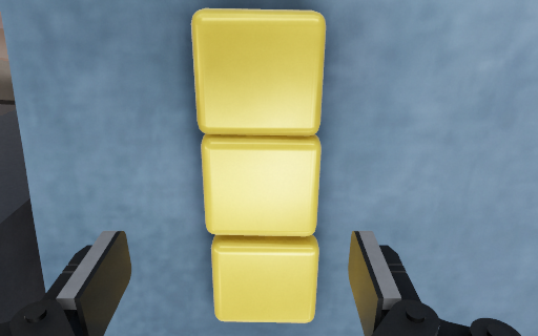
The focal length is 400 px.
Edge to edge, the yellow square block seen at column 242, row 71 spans 6.5 cm.
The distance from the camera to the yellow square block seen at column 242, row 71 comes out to 20.0 cm.
